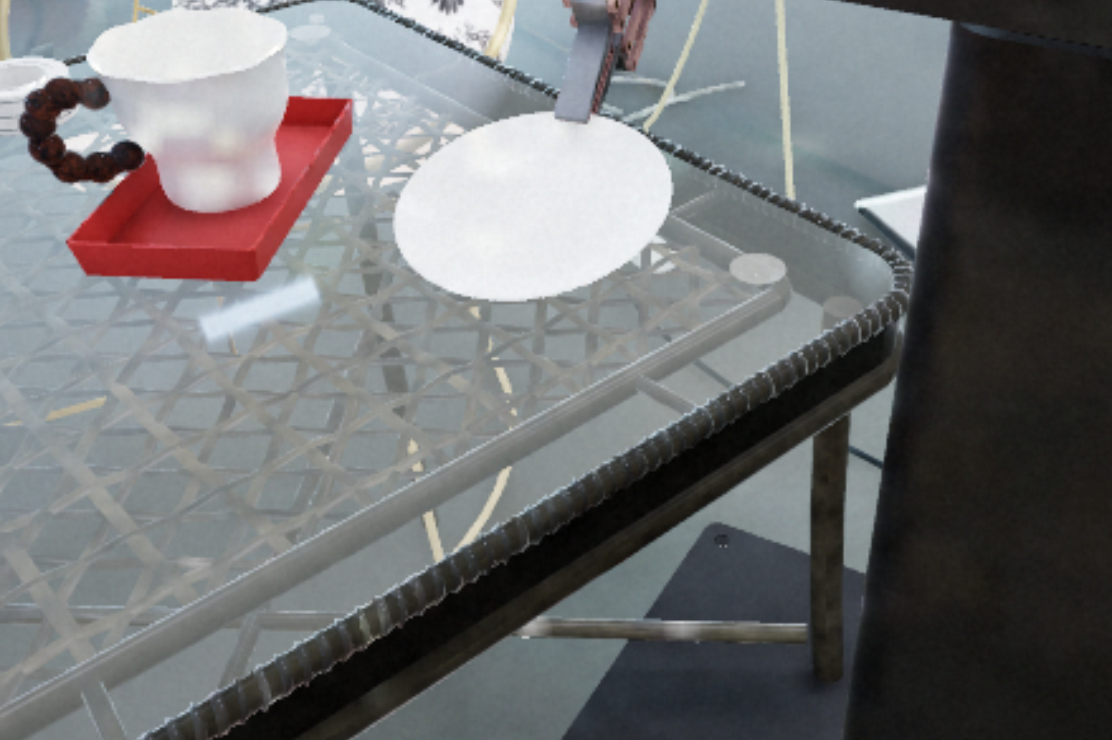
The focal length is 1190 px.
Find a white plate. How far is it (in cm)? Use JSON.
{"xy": [464, 231], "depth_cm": 65.9}
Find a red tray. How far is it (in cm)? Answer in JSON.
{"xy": [143, 247], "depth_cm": 63.9}
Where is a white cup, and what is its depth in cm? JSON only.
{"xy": [224, 87], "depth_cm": 64.9}
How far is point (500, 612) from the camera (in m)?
0.516
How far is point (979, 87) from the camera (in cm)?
32.0
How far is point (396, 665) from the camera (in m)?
0.486
